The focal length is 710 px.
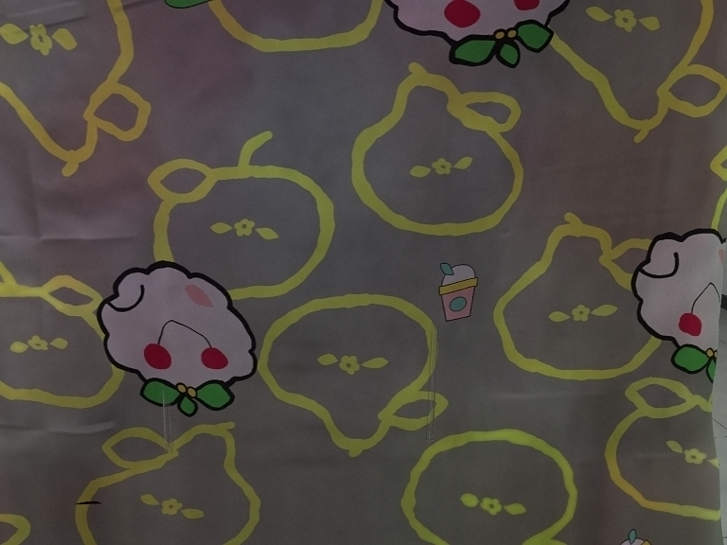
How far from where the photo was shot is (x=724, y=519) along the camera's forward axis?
6.933ft

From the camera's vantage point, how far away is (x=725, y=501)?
87.01 inches

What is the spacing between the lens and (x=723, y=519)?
211.3 cm
